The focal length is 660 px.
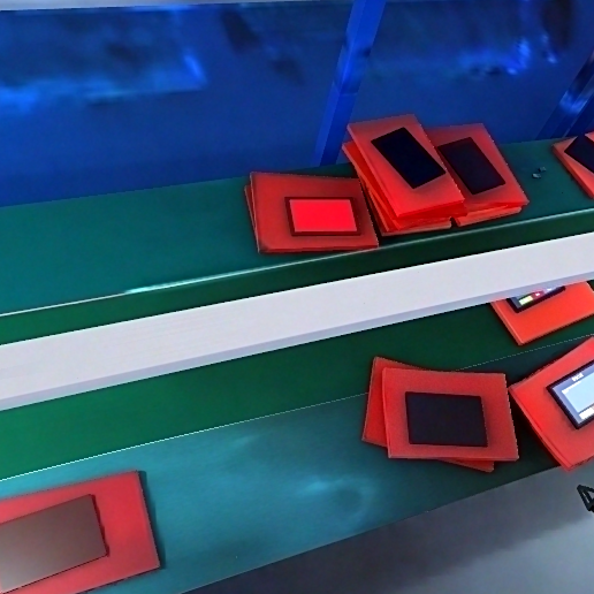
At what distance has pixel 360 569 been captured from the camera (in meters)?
2.519

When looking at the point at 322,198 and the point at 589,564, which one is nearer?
the point at 322,198

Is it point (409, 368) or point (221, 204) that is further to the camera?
point (221, 204)

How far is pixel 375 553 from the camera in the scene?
8.400ft

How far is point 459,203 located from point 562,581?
63.28 inches

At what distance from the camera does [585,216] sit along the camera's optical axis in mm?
2594

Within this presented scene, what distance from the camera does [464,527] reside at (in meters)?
2.670

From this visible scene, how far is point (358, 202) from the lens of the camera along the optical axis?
2.364 metres

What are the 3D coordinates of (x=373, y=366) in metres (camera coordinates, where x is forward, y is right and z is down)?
(2.063, 0.241, 0.219)

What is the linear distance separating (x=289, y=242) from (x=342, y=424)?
638mm

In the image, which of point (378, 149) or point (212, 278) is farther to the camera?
point (378, 149)

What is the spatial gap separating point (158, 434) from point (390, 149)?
1287 mm

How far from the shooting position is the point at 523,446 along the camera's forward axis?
6.631 ft

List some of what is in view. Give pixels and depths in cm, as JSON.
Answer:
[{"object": "tablet", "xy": [74, 520], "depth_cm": 167.8}, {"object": "red tray", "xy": [575, 452], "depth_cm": 198.1}]

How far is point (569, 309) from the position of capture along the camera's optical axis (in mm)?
2310

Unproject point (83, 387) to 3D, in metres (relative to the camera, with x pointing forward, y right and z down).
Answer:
(0.793, -0.251, 0.107)

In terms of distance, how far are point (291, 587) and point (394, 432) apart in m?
0.921

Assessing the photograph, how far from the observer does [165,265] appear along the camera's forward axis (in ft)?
7.056
